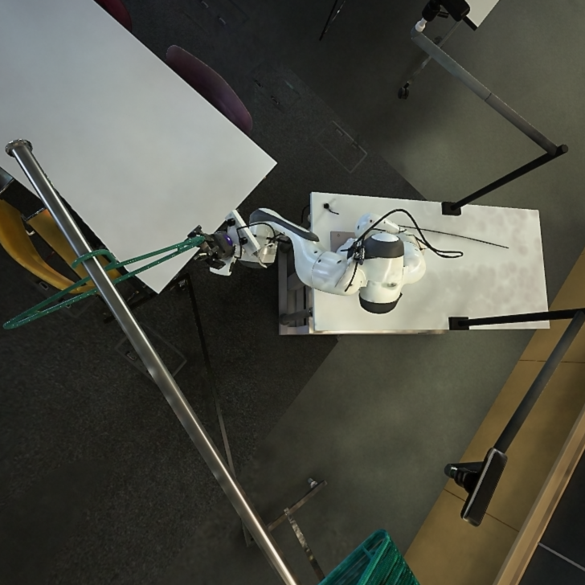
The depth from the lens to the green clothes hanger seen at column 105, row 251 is 0.60 m.
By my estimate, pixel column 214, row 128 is 1.58 m from the camera.
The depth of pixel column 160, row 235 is 1.46 m.
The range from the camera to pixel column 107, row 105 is 1.47 m.
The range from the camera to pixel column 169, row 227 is 1.47 m.
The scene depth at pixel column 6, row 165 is 1.35 m.
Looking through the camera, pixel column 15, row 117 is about 1.38 m away.
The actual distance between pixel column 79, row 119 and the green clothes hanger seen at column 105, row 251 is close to 1.16 m.
